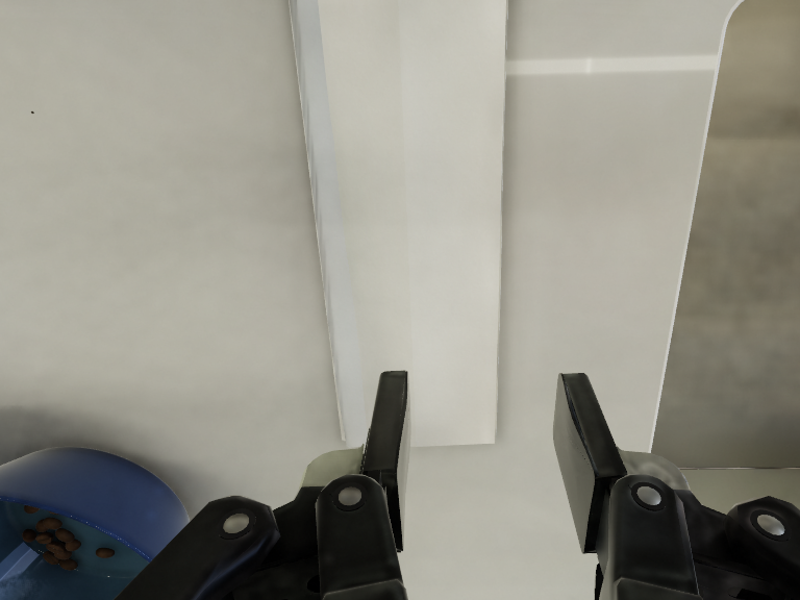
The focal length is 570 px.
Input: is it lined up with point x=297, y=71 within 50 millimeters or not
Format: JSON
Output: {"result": false}
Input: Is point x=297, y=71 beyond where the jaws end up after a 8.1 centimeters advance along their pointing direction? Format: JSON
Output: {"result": true}
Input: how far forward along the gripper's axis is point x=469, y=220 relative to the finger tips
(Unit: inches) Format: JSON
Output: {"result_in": 5.2}
